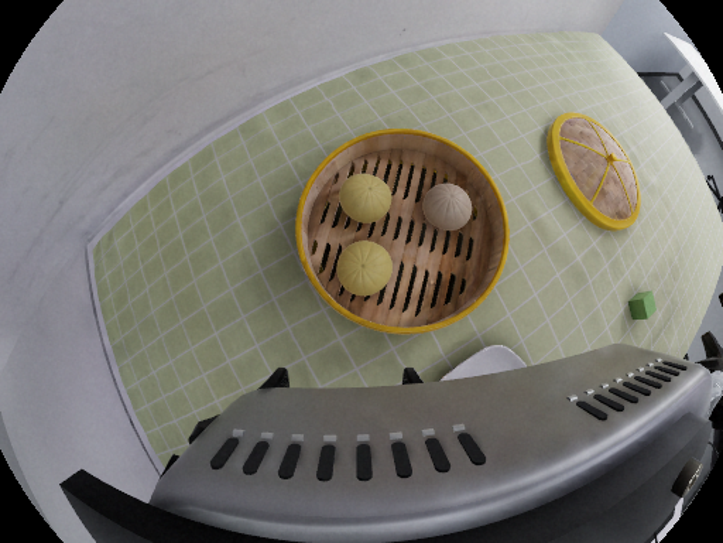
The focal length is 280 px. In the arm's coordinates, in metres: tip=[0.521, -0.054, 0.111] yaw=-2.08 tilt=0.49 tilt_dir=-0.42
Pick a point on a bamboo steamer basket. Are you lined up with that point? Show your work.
Bamboo steamer basket: pixel (369, 156)
Spot straight below the gripper: (360, 349)
Error right in the picture ~ 0.013 m
Error up in the picture ~ 0.225 m
Picture right, in the arm's axes = (cos(yaw), sin(yaw)) = (cos(-2.08), sin(-2.08)) = (-0.487, -0.873)
Picture up, in the arm's axes = (-sin(yaw), cos(yaw)) = (0.873, -0.487)
Move = error right * picture right + error up * picture up = 0.013 * (-0.487, -0.873) + 0.225 * (0.873, -0.487) = (0.190, -0.121) m
Target = tip + move = (0.521, -0.054) + (0.190, -0.121) = (0.711, -0.175) m
Distance to move = sqrt(0.190**2 + (-0.121)**2) = 0.225 m
Lined up (within 0.02 m)? 0.225 >= 0.02, so no
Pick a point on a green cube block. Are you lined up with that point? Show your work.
Green cube block: pixel (641, 311)
Spot straight below the gripper: (360, 349)
Error right in the picture ~ 0.428 m
Error up in the picture ~ 0.019 m
Picture right, in the arm's axes = (cos(yaw), sin(yaw)) = (cos(-2.08), sin(-2.08)) = (-0.487, -0.873)
Picture up, in the arm's axes = (-sin(yaw), cos(yaw)) = (0.873, -0.487)
Move = error right * picture right + error up * picture up = 0.428 * (-0.487, -0.873) + 0.019 * (0.873, -0.487) = (-0.192, -0.383) m
Target = tip + move = (0.521, -0.054) + (-0.192, -0.383) = (0.329, -0.437) m
Distance to move = sqrt((-0.192)**2 + (-0.383)**2) = 0.428 m
Lined up (within 0.02 m)? 0.428 >= 0.02, so no
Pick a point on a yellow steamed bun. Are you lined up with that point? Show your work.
Yellow steamed bun: pixel (360, 272)
Spot straight below the gripper: (360, 349)
Error right in the picture ~ 0.004 m
Error up in the picture ~ 0.079 m
Picture right, in the arm's axes = (cos(yaw), sin(yaw)) = (cos(-2.08), sin(-2.08)) = (-0.487, -0.873)
Picture up, in the arm's axes = (-sin(yaw), cos(yaw)) = (0.873, -0.487)
Move = error right * picture right + error up * picture up = 0.004 * (-0.487, -0.873) + 0.079 * (0.873, -0.487) = (0.067, -0.042) m
Target = tip + move = (0.521, -0.054) + (0.067, -0.042) = (0.588, -0.096) m
Distance to move = sqrt(0.067**2 + (-0.042)**2) = 0.079 m
Lined up (within 0.02 m)? 0.079 >= 0.02, so no
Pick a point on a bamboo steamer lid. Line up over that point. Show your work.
Bamboo steamer lid: pixel (589, 167)
Spot straight below the gripper: (360, 349)
Error right in the picture ~ 0.345 m
Error up in the picture ~ 0.239 m
Picture right, in the arm's axes = (cos(yaw), sin(yaw)) = (cos(-2.08), sin(-2.08)) = (-0.487, -0.873)
Picture up, in the arm's axes = (-sin(yaw), cos(yaw)) = (0.873, -0.487)
Move = error right * picture right + error up * picture up = 0.345 * (-0.487, -0.873) + 0.239 * (0.873, -0.487) = (0.041, -0.418) m
Target = tip + move = (0.521, -0.054) + (0.041, -0.418) = (0.562, -0.472) m
Distance to move = sqrt(0.041**2 + (-0.418)**2) = 0.420 m
Lined up before the move (within 0.02 m)? 0.420 >= 0.02, so no
